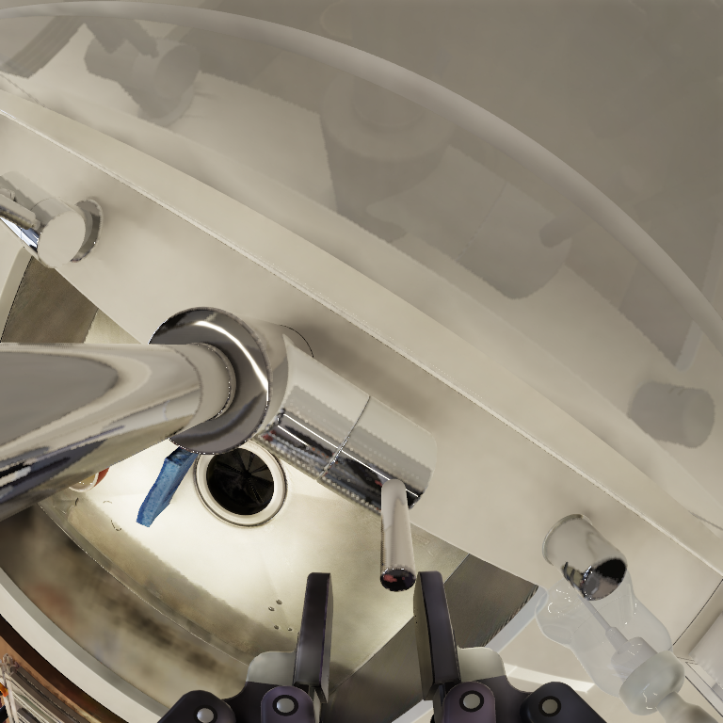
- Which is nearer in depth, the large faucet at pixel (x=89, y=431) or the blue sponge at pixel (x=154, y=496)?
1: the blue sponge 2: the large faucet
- 2
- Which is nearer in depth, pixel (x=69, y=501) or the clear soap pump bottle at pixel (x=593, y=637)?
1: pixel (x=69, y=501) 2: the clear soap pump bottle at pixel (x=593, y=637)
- 2
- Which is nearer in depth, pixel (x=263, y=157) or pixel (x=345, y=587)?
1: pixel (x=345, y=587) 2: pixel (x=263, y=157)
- 2
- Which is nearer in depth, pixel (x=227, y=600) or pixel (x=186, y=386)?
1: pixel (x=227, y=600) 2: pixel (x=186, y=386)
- 2
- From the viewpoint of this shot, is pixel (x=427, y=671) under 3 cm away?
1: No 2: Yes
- 1
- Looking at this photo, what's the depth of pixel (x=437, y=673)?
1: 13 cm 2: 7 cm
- 2
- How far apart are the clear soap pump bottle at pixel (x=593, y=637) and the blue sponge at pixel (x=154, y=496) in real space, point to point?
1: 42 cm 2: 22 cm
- 1
